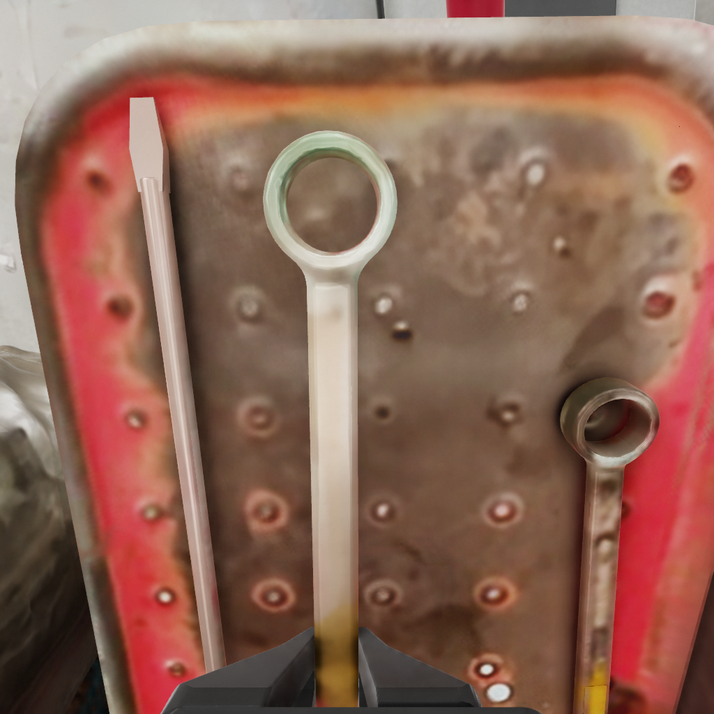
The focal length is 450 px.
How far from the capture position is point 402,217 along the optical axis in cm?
14.3

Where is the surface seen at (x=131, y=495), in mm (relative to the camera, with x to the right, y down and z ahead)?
(-88, 54, 174)

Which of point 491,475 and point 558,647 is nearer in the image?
point 491,475

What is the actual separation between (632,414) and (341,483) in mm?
111

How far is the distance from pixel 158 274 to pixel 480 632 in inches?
7.62

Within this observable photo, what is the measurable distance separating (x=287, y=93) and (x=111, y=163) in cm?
5.9

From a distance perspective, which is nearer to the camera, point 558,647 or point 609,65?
point 609,65

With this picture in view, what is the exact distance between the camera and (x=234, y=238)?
0.145 meters

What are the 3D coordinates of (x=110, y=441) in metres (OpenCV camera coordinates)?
(-0.092, 0.032, 0.167)

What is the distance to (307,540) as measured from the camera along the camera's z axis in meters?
0.180

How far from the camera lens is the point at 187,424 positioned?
0.501 ft

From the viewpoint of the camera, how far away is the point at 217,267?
148mm

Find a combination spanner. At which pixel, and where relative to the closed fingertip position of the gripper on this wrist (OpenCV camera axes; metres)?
(339, 676), offset (0.001, 0.000, -0.015)

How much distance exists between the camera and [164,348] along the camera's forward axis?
0.478ft

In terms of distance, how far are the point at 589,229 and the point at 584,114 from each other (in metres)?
0.034

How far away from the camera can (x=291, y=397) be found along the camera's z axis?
0.531ft

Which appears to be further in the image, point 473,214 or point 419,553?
point 419,553

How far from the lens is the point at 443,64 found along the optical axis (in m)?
0.129
